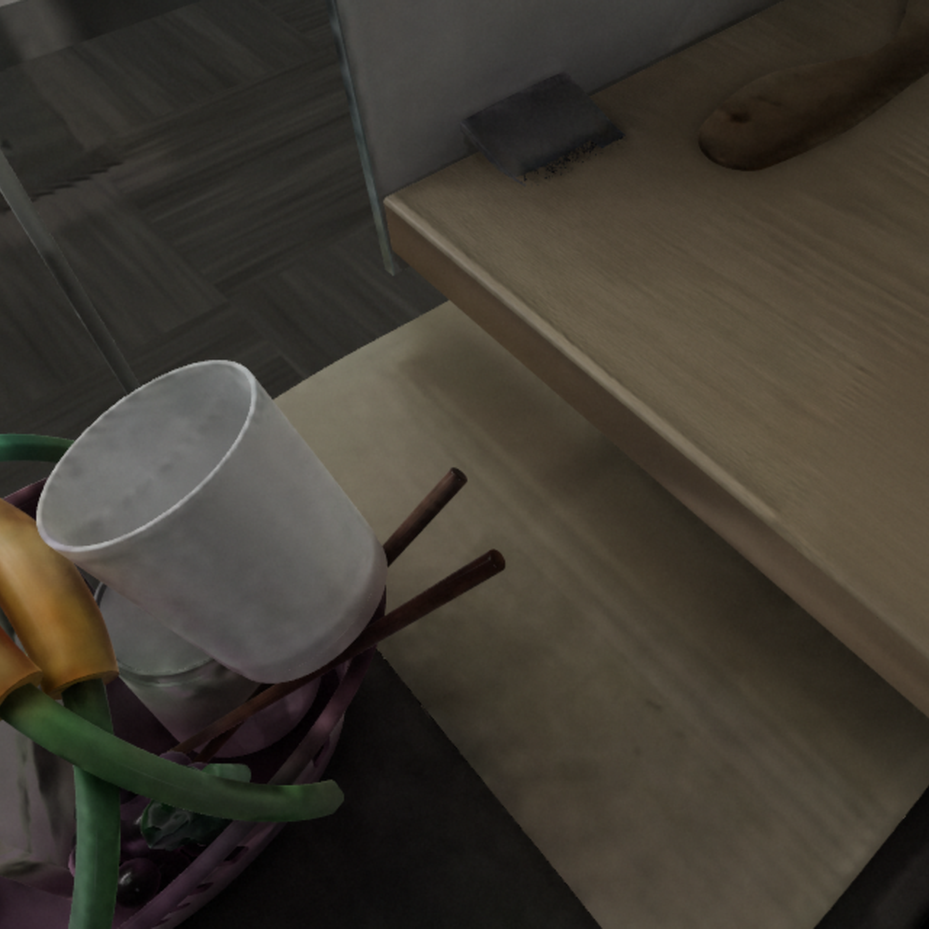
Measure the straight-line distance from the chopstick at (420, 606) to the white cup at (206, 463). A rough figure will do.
About 9 centimetres.
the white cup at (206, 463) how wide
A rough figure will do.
About 7 centimetres.
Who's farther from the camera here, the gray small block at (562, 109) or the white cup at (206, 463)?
The gray small block.
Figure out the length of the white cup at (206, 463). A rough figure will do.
About 10 centimetres.
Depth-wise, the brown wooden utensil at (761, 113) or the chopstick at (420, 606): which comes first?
The chopstick.
